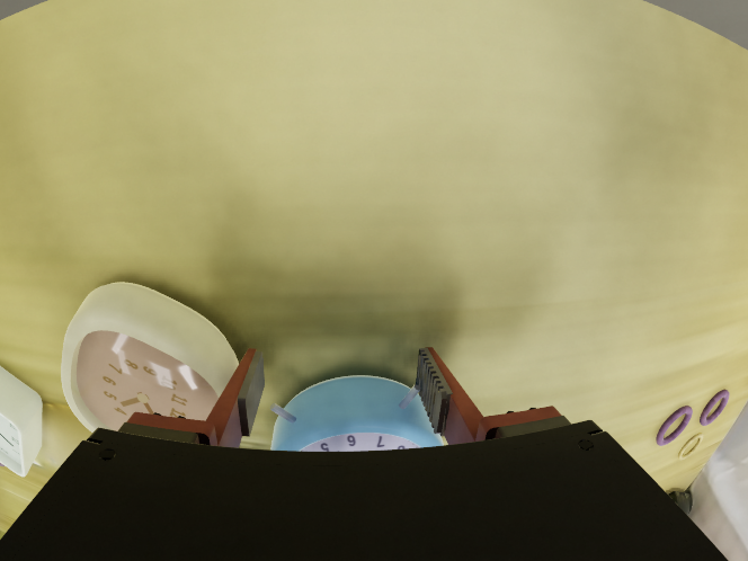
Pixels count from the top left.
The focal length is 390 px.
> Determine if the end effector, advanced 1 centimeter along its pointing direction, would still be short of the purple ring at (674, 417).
yep
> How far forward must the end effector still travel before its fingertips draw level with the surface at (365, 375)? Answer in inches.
0.4 inches
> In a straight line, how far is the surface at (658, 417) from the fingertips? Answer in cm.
27.9 centimeters
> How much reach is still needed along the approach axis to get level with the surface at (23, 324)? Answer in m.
0.011 meters
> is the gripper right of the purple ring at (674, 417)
nope
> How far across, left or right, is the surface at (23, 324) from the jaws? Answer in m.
left: 0.190 meters
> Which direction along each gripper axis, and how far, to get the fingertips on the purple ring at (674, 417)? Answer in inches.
right: 11.1 inches, then down: 3.7 inches, then forward: 0.8 inches
